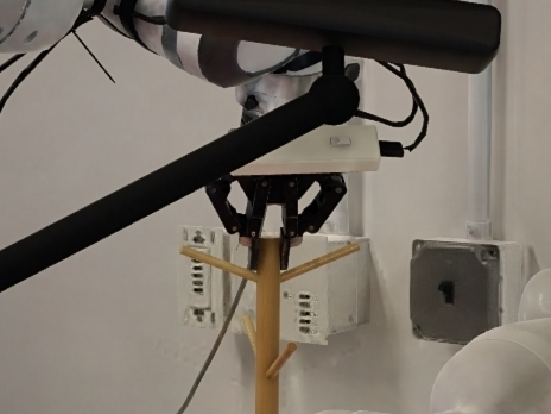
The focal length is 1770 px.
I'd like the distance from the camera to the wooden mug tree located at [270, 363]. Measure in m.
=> Roughly 1.7 m from the viewpoint.
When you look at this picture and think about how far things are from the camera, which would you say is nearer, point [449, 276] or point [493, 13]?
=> Point [493, 13], by the look of it.
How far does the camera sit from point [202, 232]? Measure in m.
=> It's about 2.0 m away.
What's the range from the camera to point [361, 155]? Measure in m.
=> Looks like 1.5 m.
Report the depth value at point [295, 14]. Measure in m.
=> That's 0.9 m.
